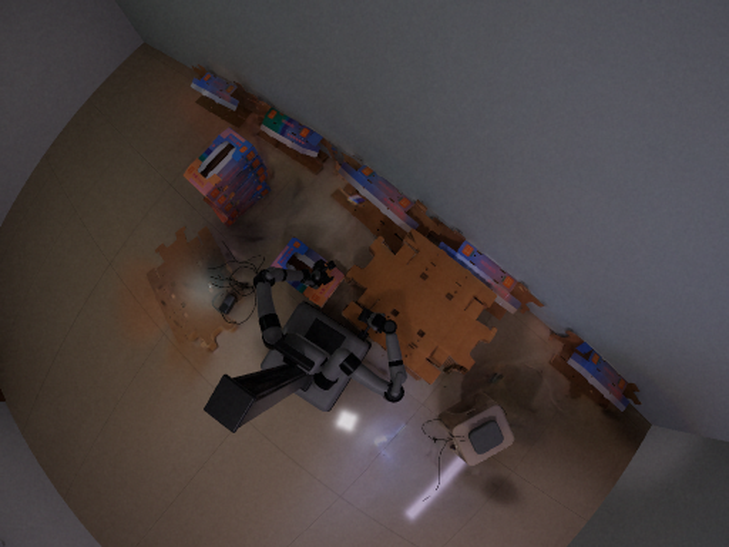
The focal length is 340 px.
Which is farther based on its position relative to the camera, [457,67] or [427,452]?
[427,452]

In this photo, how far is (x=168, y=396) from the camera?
1.99m

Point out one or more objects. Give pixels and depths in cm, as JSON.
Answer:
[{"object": "stacked box", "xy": [232, 200], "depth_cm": 196.9}, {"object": "cardboard box", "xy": [383, 194], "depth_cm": 194.8}, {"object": "cardboard packaging", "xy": [218, 86], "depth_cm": 218.1}]

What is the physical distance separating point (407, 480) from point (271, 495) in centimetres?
89.1

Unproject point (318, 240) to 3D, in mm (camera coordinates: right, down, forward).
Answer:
(-296, -214, 2172)

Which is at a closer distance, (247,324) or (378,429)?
(378,429)

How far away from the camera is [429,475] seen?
6.123ft

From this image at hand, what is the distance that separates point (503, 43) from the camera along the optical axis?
2.277 feet

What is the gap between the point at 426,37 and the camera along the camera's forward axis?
85.0 centimetres

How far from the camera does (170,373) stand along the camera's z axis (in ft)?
6.64

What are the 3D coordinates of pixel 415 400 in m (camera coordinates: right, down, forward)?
(0.306, 0.771, 1.964)

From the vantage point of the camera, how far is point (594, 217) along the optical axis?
0.97 meters

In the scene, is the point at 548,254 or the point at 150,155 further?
the point at 150,155

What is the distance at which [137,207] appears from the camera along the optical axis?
2.27 metres

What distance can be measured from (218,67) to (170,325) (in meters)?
1.94

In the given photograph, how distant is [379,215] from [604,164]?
1.53 m

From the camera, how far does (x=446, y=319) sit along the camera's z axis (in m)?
1.76

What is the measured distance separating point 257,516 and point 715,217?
107.52 inches
